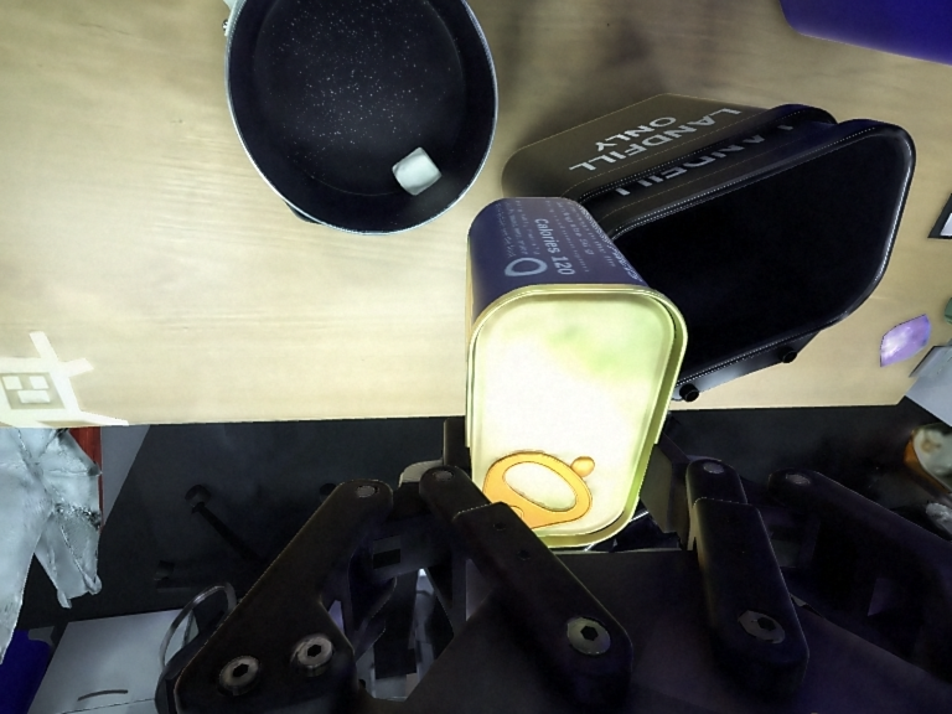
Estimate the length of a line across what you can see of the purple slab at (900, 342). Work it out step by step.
Real span ≈ 6.9 cm
Endpoints: (880, 350), (929, 331)
Apparent span = √((929 - 880)² + (350 - 331)²) = 53 px
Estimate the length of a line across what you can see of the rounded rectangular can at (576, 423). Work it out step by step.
Real span ≈ 12.0 cm
Endpoints: (576, 202), (576, 546)
Apparent span = 546 - 202 = 344 px
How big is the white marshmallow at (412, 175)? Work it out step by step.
Real span ≈ 3.0 cm
Endpoints: (400, 184), (431, 161)
Apparent span = √((431 - 400)² + (184 - 161)²) = 39 px
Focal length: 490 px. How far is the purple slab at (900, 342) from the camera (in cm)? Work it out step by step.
Distance from the camera = focal length × real span / apparent span = 490 × 6.9 / 53 = 63.8 cm
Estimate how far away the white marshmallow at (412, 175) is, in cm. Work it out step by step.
Distance from the camera = focal length × real span / apparent span = 490 × 3.0 / 39 = 37.7 cm
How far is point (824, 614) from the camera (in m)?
0.109
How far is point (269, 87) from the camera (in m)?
0.345
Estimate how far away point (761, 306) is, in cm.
33.5
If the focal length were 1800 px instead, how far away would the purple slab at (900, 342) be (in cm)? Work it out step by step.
Distance from the camera = focal length × real span / apparent span = 1800 × 6.9 / 53 = 234.3 cm
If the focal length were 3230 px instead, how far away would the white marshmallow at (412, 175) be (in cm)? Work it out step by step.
Distance from the camera = focal length × real span / apparent span = 3230 × 3.0 / 39 = 248.5 cm
